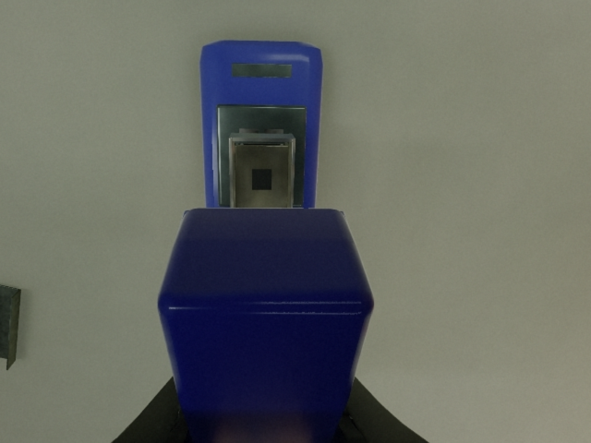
### If you measured from the camera, would the blue stapler seen at <288, 287> or pixel <230, 43> be closer?
the blue stapler seen at <288, 287>

### Pixel <269, 92>: how much farther than pixel <198, 355> in centimeters?
about 6.5 cm

### How much distance separates the camera from pixel <222, 164> in centimeters?
about 10.8 cm

### Do you think pixel <260, 45> or pixel <5, 350> is closer to the camera?
pixel <260, 45>

### Measure how far the blue stapler seen at <288, 287> and pixel <260, 45> are from each other. Report lengths in centimeters.
about 8.4 cm

